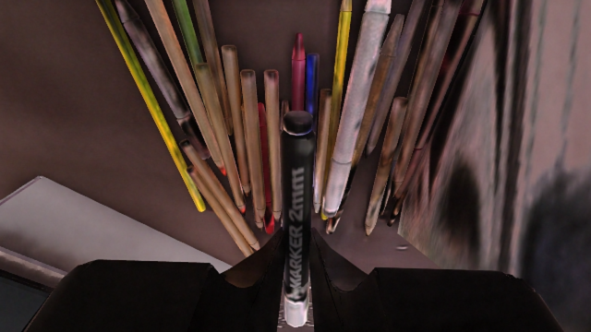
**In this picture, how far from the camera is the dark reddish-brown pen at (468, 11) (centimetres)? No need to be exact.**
roughly 13 centimetres

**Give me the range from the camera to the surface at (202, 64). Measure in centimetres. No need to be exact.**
roughly 14 centimetres

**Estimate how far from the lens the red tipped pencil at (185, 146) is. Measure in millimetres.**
roughly 178 millimetres

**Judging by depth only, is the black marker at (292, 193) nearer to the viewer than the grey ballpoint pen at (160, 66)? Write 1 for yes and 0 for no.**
1

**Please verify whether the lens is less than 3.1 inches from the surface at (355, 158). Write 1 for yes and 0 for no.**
0

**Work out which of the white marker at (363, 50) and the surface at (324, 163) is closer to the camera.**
the white marker at (363, 50)

